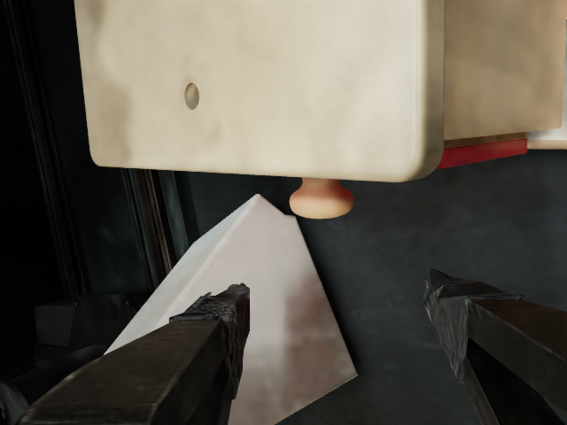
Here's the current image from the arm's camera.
[INFO] the surface at (367,304) depth from viewpoint: 0.261 metres.
[INFO] the surface at (469,165) camera depth: 0.211 metres.
[INFO] the surface at (168,82) depth beyond the surface at (306,130): 0.038 metres.
